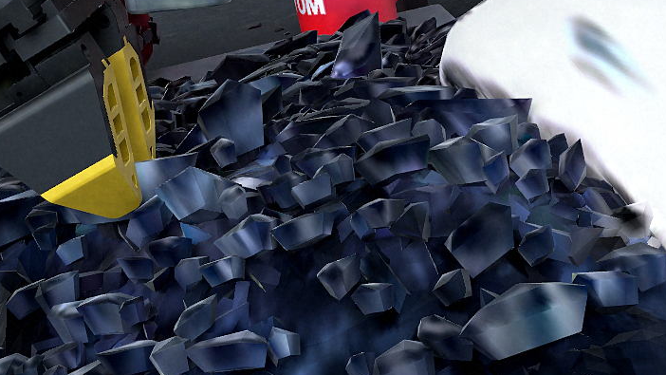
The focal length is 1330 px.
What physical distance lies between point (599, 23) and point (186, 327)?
0.217 metres

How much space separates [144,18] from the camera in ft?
3.330

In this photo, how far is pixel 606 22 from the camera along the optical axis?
562 mm

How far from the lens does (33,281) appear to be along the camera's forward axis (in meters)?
0.591

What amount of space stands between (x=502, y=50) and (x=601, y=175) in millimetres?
78

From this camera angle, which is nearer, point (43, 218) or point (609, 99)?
point (609, 99)

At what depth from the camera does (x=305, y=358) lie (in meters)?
0.495

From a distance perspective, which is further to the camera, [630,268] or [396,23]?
[396,23]

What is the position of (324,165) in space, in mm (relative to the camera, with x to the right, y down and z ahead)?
(-3, -8, 514)

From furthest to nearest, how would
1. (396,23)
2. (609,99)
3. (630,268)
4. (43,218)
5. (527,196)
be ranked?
(396,23), (43,218), (609,99), (527,196), (630,268)

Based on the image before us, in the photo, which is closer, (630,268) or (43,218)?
(630,268)

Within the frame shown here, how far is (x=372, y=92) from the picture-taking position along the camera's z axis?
61.1 cm

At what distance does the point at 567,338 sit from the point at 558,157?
0.105 m

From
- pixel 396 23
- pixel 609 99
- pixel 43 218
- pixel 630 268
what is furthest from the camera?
pixel 396 23

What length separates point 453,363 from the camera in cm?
46.5

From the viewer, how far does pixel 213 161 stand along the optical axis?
579mm

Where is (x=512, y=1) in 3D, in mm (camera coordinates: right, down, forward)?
(79, -82, 589)

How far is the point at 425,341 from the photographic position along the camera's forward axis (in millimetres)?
456

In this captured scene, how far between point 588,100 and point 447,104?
2.47 inches

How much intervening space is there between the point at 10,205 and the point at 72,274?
0.192 ft

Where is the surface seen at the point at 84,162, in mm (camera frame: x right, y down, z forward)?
(-99, -10, 531)

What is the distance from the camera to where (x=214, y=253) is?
0.542m

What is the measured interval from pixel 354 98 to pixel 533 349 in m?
0.179
